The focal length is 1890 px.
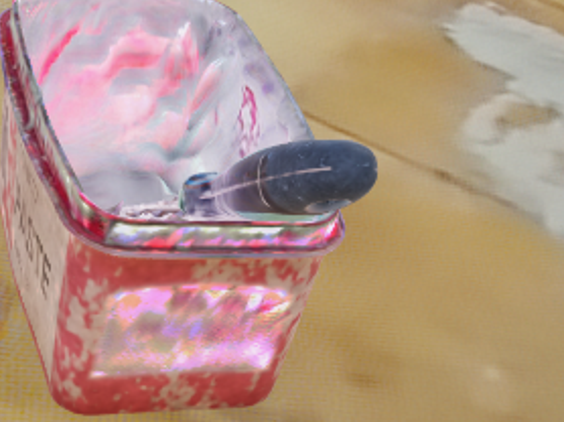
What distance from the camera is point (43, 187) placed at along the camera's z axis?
0.639 metres

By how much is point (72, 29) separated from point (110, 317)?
150 mm

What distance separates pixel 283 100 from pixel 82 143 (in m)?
0.105

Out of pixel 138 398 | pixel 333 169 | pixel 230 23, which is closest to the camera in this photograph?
pixel 333 169

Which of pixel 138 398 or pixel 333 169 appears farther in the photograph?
pixel 138 398

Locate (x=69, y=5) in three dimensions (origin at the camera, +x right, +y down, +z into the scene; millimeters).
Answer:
(-81, -78, 719)

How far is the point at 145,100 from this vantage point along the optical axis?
0.752 metres

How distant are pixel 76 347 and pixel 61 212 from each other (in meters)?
0.051

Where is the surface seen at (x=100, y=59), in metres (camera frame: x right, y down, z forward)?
(-0.071, -0.059, 0.735)

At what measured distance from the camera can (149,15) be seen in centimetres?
73.4

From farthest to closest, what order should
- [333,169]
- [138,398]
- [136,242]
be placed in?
1. [138,398]
2. [136,242]
3. [333,169]

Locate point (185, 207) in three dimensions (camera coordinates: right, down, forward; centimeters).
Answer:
(-3.3, -0.1, 64.8)

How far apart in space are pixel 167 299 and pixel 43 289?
0.052 meters

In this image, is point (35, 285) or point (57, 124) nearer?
point (35, 285)

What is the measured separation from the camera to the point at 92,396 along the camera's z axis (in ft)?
2.116

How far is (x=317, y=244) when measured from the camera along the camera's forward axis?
2.059 feet

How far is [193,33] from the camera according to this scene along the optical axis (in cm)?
74.0

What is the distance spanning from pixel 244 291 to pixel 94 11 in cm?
15.3

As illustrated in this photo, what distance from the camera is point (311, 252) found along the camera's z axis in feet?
2.046

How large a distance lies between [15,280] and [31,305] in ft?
0.094

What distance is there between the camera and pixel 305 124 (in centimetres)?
67.3

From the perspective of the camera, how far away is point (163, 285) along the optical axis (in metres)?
0.619
